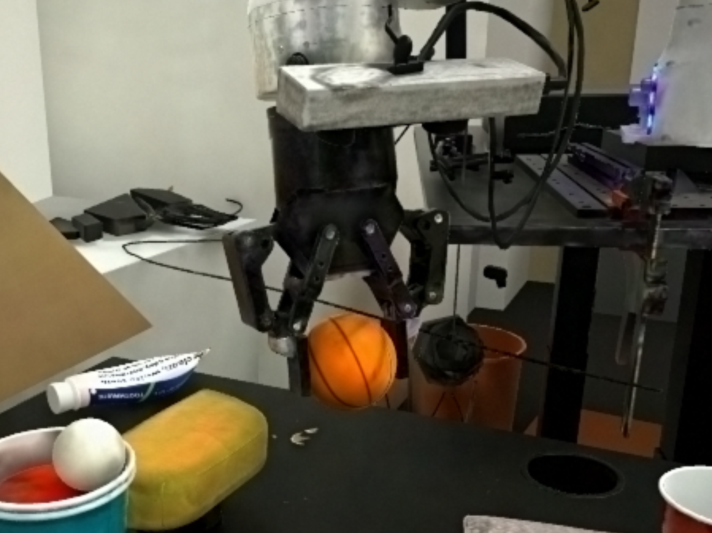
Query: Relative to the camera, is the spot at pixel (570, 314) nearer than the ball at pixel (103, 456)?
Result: No.
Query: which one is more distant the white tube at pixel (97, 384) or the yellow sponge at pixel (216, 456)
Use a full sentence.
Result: Of the two, the white tube at pixel (97, 384) and the yellow sponge at pixel (216, 456), the farther is the white tube.
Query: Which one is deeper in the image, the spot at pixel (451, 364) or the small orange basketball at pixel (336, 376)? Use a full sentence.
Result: Between the small orange basketball at pixel (336, 376) and the spot at pixel (451, 364), the one lying at greater depth is the spot at pixel (451, 364).
